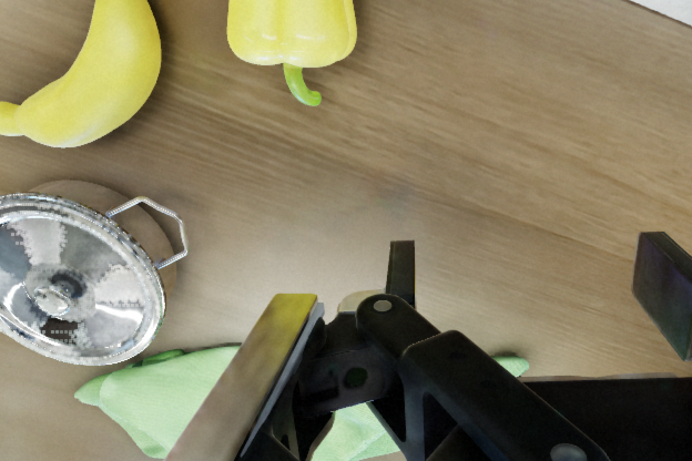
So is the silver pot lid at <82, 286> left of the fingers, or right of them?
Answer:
Left.
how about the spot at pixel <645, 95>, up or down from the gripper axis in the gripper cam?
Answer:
Up.
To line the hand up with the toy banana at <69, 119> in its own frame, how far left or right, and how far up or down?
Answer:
Left: 17.7 centimeters; up: 3.0 centimeters.
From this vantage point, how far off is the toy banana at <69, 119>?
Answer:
About 22.4 centimeters.
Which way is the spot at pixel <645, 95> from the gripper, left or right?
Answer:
Right.
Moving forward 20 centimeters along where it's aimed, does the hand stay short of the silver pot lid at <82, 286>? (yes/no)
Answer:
No.
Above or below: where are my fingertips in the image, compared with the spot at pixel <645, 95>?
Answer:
Below.
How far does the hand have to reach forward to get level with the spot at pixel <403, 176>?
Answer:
About 9.7 centimeters.
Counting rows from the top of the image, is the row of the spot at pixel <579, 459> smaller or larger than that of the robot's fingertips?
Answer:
Larger.
